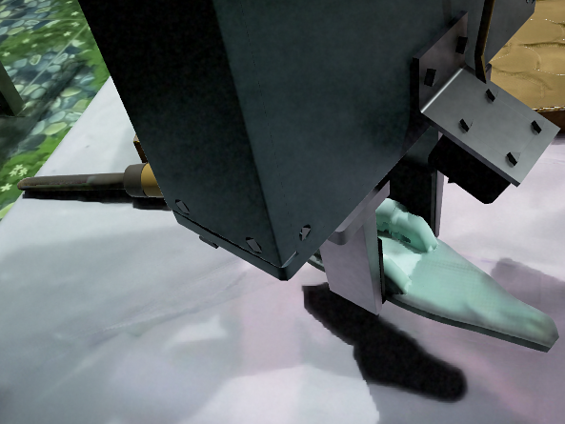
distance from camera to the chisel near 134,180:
0.340 meters.
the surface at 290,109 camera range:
0.121 meters.
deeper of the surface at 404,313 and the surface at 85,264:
The surface at 85,264.
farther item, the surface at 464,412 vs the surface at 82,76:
The surface at 82,76.
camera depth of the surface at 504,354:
0.246 meters.
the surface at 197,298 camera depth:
0.294 meters.
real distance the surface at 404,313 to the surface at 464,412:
0.052 meters.
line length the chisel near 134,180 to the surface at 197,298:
0.089 meters.
